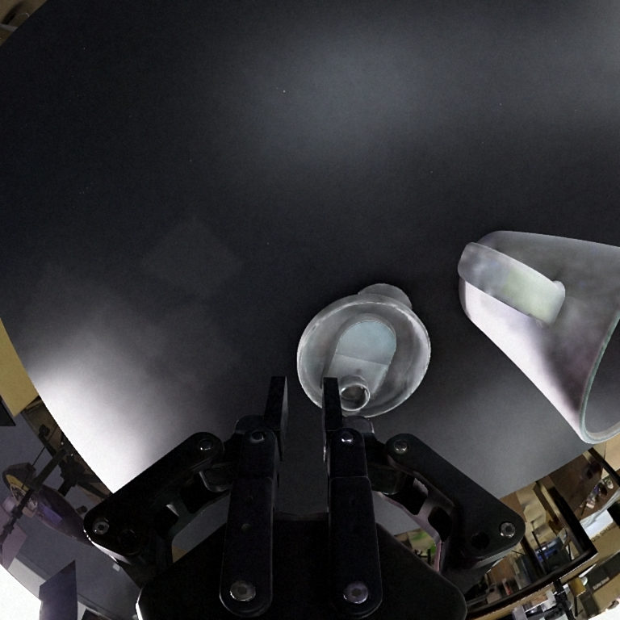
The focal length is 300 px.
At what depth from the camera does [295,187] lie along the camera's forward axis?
0.167m

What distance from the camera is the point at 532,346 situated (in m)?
0.106

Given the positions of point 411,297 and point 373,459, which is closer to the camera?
point 373,459

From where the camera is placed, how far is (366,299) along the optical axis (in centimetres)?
17.1

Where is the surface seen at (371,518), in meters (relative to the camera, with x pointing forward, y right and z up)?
(0.065, 0.016, -0.054)

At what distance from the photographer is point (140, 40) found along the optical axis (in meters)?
0.124

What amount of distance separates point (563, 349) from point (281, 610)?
121mm

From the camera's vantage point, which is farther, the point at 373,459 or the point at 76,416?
the point at 76,416

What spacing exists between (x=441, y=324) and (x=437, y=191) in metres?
0.090

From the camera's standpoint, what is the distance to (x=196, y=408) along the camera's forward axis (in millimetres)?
221

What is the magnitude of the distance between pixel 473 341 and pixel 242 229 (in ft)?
0.593

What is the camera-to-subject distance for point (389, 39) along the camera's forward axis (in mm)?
131

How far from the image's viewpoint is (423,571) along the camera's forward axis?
0.172 ft

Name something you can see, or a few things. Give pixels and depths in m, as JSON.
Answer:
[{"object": "lid", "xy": [384, 350], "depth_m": 0.192}]

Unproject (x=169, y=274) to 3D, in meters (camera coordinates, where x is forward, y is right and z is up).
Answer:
(0.184, -0.093, 0.024)

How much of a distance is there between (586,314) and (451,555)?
0.295ft

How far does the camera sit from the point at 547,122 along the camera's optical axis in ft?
0.470

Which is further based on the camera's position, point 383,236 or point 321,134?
point 383,236
